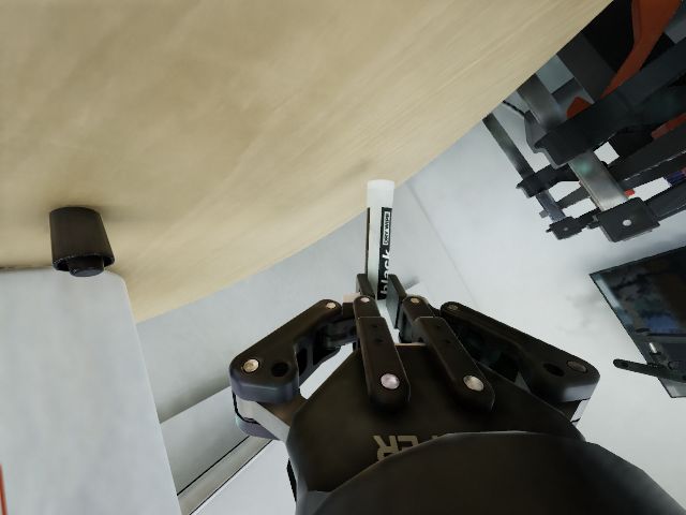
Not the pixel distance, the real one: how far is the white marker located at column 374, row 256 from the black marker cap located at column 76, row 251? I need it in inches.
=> Roughly 5.6 in.
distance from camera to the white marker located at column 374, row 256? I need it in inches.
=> Roughly 6.3 in.
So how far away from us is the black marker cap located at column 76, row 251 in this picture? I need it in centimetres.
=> Roughly 9.3 cm.
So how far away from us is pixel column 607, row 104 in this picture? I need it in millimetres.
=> Roughly 213 mm.
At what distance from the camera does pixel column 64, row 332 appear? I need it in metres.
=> Roughly 0.120 m.
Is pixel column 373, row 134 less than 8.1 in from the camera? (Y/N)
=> Y.
